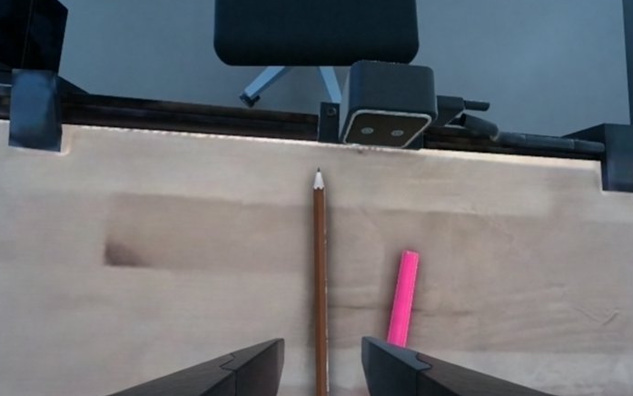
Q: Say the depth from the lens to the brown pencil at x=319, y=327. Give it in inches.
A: Close to 5.8 inches.
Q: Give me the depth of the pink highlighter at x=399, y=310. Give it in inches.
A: I'd say 5.9 inches.
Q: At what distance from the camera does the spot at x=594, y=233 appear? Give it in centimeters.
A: The camera is 16.9 centimeters from the spot at x=594, y=233.
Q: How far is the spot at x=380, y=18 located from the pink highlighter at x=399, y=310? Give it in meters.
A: I'd say 0.626 meters.
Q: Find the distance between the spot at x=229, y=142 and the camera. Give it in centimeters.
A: Estimated at 16.3 centimeters.
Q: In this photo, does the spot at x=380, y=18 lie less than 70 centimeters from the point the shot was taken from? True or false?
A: True.
